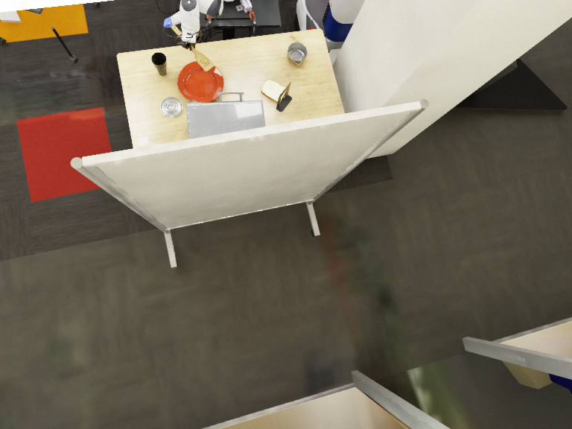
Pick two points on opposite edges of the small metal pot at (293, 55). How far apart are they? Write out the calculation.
Actual span ≈ 13.7 cm
Edge pixels: (297, 41), (297, 64)
Span in pixels = 64 - 41 = 23 px
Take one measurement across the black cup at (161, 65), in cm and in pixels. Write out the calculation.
Actual span ≈ 12.9 cm
Edge pixels: (155, 52), (166, 74)
Span in pixels = √((166 - 155)² + (74 - 52)²) = 25 px
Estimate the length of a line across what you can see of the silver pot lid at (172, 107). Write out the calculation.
Actual span ≈ 12.0 cm
Edge pixels: (160, 107), (182, 107)
Span in pixels = 182 - 160 = 22 px
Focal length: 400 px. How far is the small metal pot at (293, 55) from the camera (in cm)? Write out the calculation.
Depth = focal length × actual span / span in pixels = 400 × 13.7 / 23 = 238.3 cm
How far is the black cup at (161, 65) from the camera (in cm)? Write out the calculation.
Depth = focal length × actual span / span in pixels = 400 × 12.9 / 25 = 206.4 cm
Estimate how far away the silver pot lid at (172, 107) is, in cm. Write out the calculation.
Depth = focal length × actual span / span in pixels = 400 × 12.0 / 22 = 218.2 cm
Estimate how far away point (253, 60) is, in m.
2.37
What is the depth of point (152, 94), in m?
2.24
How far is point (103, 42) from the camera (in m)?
3.07
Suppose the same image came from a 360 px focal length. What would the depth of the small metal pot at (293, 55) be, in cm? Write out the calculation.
Depth = focal length × actual span / span in pixels = 360 × 13.7 / 23 = 214.4 cm
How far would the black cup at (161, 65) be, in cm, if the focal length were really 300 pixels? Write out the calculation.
Depth = focal length × actual span / span in pixels = 300 × 12.9 / 25 = 154.8 cm
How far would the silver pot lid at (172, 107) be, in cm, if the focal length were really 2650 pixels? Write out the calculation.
Depth = focal length × actual span / span in pixels = 2650 × 12.0 / 22 = 1445.5 cm
